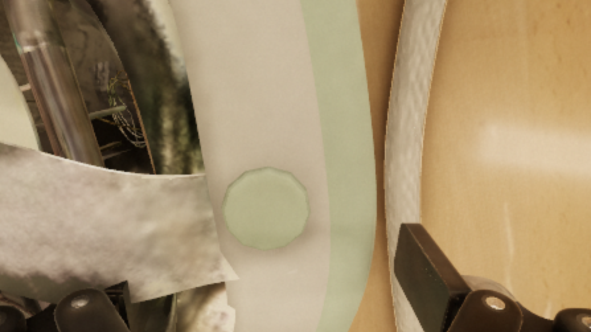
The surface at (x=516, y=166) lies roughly 14.3 centimetres from the fingertips.
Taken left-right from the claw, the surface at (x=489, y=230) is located 12.2 centimetres right.
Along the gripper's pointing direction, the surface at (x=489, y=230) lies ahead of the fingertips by 5.3 centimetres.
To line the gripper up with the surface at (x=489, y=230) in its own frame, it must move 3.5 centimetres down.
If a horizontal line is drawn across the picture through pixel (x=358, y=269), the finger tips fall above it.
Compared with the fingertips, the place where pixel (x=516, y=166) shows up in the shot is higher.
